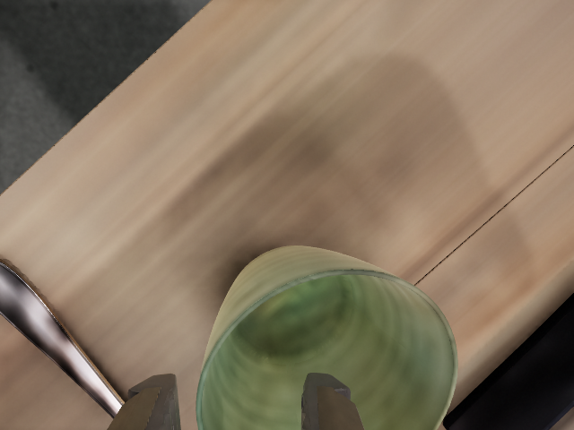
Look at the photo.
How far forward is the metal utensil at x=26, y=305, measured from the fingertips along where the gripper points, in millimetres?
45 mm
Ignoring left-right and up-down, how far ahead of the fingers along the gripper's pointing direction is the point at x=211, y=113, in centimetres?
6.4 cm
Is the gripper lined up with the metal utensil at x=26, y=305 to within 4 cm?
no
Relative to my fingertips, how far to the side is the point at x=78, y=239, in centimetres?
left: 6.4 cm
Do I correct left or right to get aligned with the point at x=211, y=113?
left
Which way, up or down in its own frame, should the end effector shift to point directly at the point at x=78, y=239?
up
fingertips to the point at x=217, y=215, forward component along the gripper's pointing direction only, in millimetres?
65 mm
